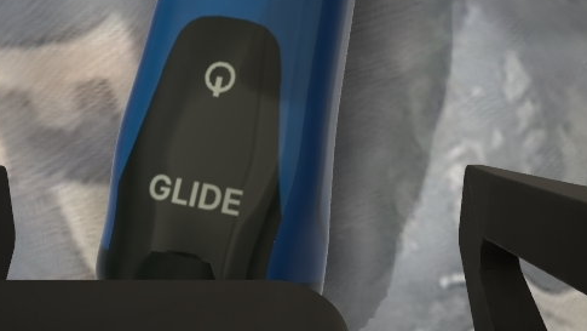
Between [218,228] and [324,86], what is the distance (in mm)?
37

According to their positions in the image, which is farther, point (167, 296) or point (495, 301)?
point (495, 301)

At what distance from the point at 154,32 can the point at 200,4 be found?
0.012 metres

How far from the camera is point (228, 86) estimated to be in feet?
0.609

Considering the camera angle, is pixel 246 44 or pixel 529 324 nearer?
pixel 529 324

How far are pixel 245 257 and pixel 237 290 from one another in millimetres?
119

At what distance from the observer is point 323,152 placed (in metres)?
0.191

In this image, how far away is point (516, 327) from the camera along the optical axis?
4.99 inches

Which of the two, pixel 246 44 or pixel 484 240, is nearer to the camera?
pixel 484 240

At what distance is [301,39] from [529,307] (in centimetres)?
8.0

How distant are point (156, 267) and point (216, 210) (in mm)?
17

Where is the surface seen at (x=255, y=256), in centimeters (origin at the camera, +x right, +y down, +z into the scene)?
(-0.8, 1.8, 18.2)

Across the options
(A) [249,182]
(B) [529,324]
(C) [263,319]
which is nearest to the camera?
(C) [263,319]

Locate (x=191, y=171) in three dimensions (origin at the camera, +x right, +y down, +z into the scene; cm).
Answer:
(-2.1, 0.1, 18.4)

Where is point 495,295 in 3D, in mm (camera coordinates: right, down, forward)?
(29, 19, 130)

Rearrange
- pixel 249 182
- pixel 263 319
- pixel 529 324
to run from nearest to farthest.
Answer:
1. pixel 263 319
2. pixel 529 324
3. pixel 249 182

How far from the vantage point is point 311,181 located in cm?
18.7

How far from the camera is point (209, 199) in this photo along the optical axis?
183mm

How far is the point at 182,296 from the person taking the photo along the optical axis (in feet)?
0.207

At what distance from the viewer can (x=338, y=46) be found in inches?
7.62

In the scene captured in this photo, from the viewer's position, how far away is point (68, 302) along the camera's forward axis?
0.062 metres

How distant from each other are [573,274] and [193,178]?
101mm

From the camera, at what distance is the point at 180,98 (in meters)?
0.187
